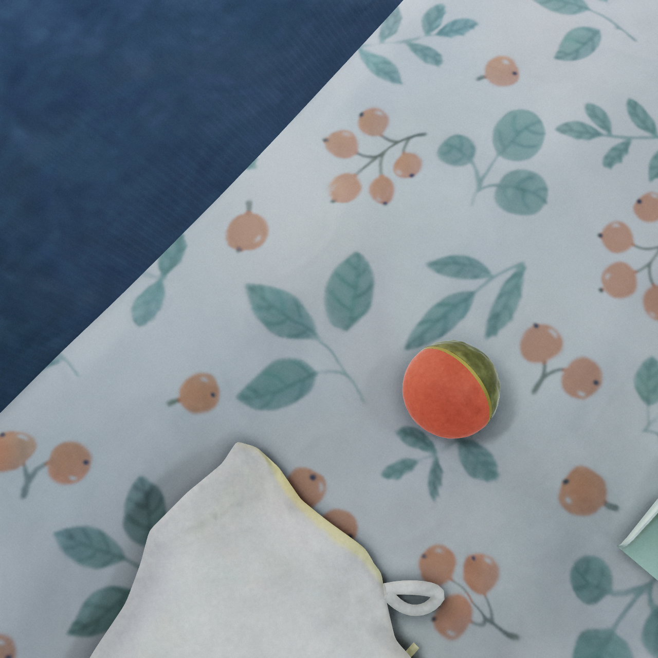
the spot at pixel <33, 239> camera distance	41.0 centimetres.
point-to-point distance the spot at pixel <49, 561>–the spot at pixel <465, 165>	31.4 centimetres.
the spot at pixel <49, 561> vs the spot at pixel <465, 165> nearer camera	The spot at pixel <49, 561>.
